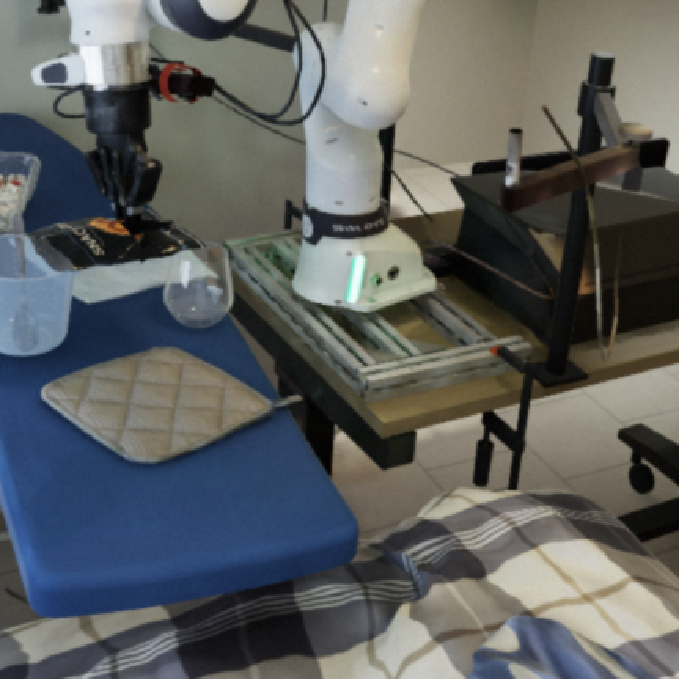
measured depth of the black packet at <118, 249> (m) ... 1.42
range the quilted beige pot holder at <209, 404> to the clear glass container at <200, 286> (m) ... 0.20
the translucent plastic measuring jug at <25, 318> z distance from camera (m) ... 1.49
